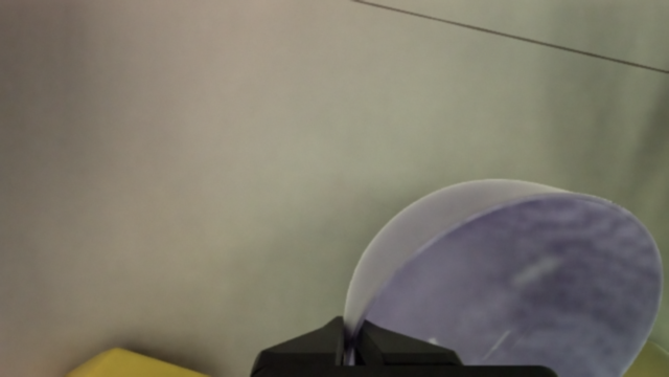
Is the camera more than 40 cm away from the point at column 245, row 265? Nope
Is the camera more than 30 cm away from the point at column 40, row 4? Nope
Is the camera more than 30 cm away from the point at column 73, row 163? Nope
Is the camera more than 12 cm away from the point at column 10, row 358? Yep
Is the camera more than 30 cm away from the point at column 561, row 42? Nope
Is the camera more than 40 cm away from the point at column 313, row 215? Nope
